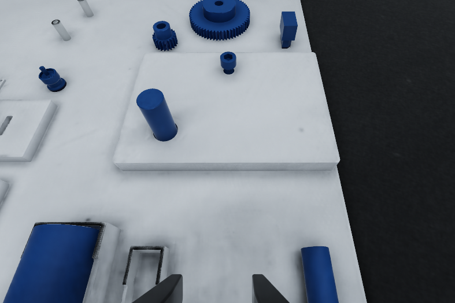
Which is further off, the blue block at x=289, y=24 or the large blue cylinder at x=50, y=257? the blue block
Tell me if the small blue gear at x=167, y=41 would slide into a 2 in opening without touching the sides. yep
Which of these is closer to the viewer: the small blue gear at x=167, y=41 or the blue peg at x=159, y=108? the blue peg
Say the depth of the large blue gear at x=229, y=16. 9.8 in
